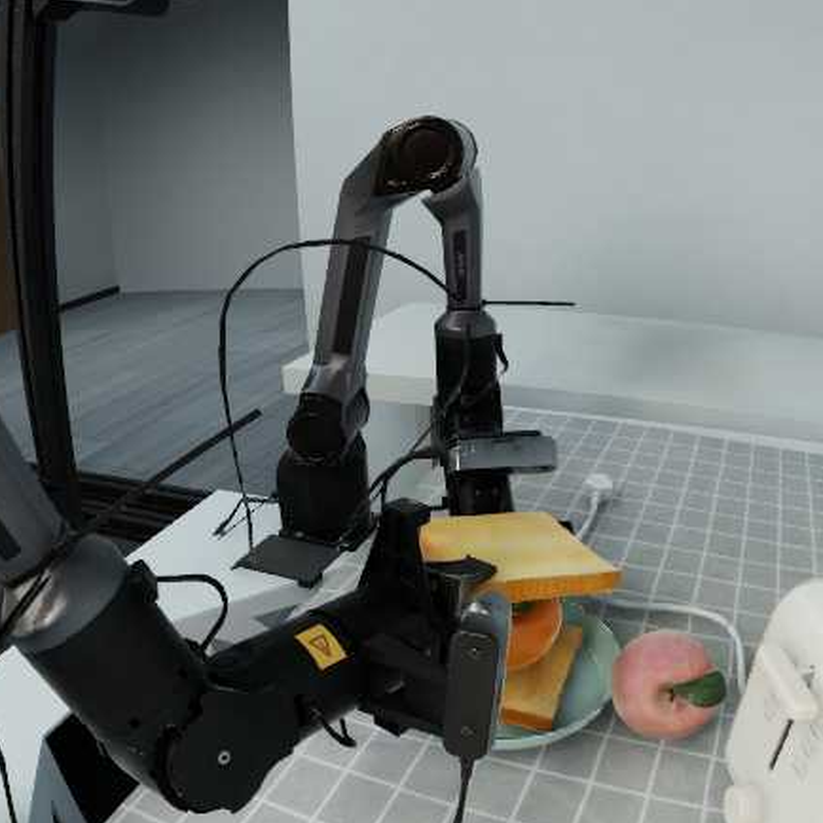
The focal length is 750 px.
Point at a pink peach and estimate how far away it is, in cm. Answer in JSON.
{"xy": [662, 676], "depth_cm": 46.6}
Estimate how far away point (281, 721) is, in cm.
31.6
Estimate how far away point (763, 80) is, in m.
1.25
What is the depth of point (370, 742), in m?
0.51
